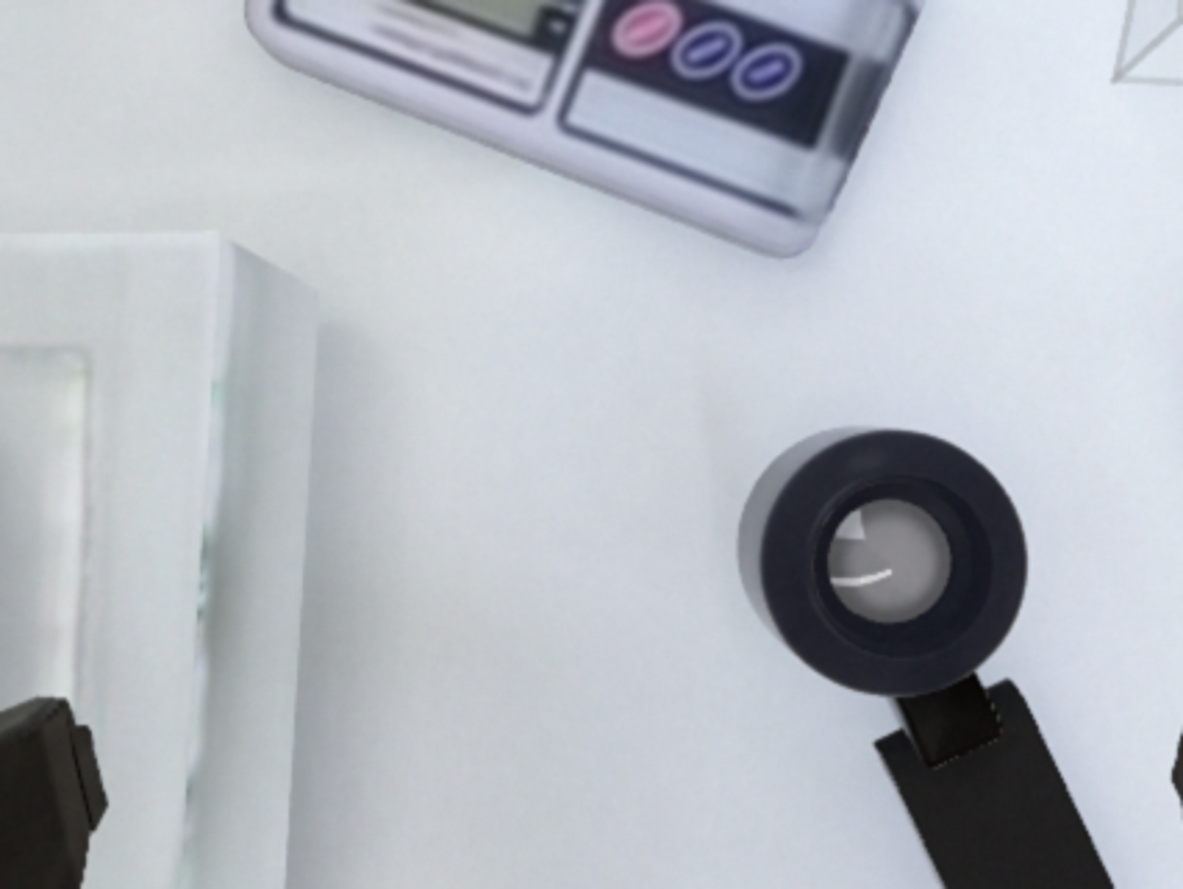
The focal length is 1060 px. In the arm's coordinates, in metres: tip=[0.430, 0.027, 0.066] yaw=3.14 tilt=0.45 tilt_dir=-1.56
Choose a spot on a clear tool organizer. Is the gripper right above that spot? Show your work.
Clear tool organizer: at (1173, 54)
Going straight down, the gripper lands at: (654, 581)
Offset right in the image ≈ 0.110 m
Offset up in the image ≈ 0.112 m
Image right, in the arm's axes = (cos(yaw), sin(yaw)) = (cos(3.14), sin(3.14)) = (-1.000, 0.002)
Image up, in the arm's axes = (-sin(yaw), cos(yaw)) = (-0.002, -1.000)
Move = offset right × image right + offset up × image up = 0.110 × (-1.000, 0.002) + 0.112 × (-0.002, -1.000) = (-0.110, -0.112) m
Goal = tip + move = (0.430, 0.027) + (-0.110, -0.112) = (0.320, -0.085) m
Distance to move = √((-0.110)² + (-0.112)²) = 0.157 m
Lined up (within 0.02 m)? 0.157 ≥ 0.02, so no
